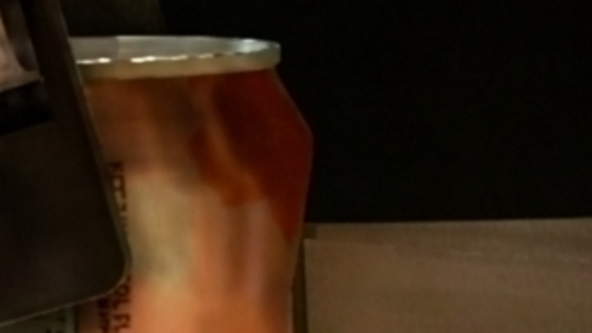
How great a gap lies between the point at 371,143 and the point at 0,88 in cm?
15.8

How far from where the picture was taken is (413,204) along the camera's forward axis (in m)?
0.448

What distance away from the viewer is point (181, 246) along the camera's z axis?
12.16 inches

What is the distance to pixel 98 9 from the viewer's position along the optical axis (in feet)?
1.205

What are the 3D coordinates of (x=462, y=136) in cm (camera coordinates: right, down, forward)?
(2.9, -0.5, 44.3)

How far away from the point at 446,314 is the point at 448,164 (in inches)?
63.31

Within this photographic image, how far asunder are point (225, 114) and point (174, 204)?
0.050ft

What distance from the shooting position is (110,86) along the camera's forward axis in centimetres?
31.2

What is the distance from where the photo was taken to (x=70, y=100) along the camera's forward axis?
0.301 m

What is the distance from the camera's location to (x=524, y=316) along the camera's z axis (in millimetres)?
1975

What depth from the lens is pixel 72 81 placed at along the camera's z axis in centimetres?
30.2

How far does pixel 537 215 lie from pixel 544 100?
0.066 feet

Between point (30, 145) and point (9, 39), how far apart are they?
0.017m

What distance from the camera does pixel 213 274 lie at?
31.0cm

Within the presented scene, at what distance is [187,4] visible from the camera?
1.514 feet

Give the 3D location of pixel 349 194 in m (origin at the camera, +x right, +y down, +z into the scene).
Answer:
(0.010, 0.005, 0.454)

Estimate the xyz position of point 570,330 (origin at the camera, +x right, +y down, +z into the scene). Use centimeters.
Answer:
(21.1, 12.6, 193.8)

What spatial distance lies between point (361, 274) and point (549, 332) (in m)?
0.223
